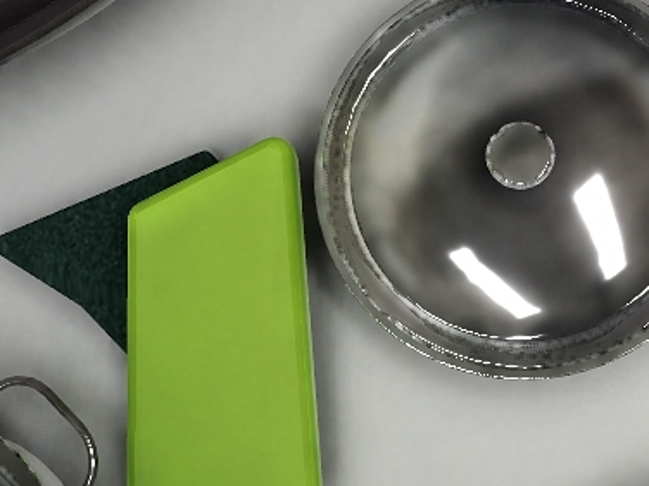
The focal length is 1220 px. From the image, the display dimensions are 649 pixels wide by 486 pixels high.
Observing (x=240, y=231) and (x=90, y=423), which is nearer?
(x=240, y=231)

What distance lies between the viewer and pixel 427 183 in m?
0.287

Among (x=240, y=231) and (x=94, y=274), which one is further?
(x=94, y=274)

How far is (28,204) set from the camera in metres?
0.339

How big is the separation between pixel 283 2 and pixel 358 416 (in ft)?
0.377

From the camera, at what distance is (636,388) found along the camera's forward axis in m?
0.303

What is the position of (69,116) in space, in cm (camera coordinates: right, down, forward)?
(-7.0, -3.5, 34.1)

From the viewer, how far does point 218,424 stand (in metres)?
0.299

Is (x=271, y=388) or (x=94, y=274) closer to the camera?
(x=271, y=388)

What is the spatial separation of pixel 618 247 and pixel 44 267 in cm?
15.1

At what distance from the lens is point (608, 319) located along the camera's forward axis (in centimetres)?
28.0

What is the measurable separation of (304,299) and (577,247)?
0.221 feet

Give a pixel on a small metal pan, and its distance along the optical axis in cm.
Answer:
[346,274], 29.2 cm

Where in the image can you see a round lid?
(456,188)

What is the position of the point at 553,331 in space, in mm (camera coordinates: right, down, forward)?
(53, 21, 281)

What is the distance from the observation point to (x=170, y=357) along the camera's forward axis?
0.981 feet

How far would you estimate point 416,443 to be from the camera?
31.1 cm

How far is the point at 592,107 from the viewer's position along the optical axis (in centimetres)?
28.2
